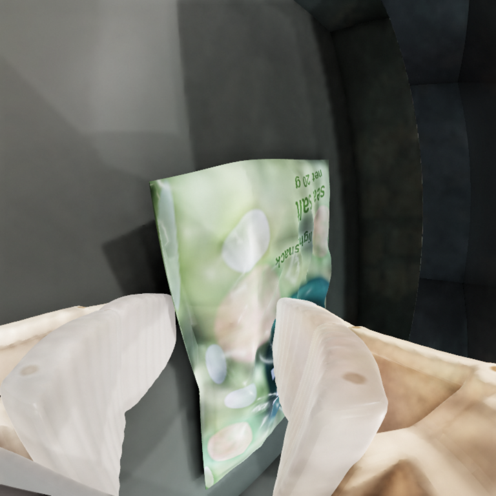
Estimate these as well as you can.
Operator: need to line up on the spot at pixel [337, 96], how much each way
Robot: right 11.6 cm, then up 19.1 cm
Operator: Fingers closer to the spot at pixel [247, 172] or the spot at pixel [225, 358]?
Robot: the spot at pixel [225, 358]
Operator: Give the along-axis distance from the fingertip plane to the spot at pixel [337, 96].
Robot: 16.9 cm
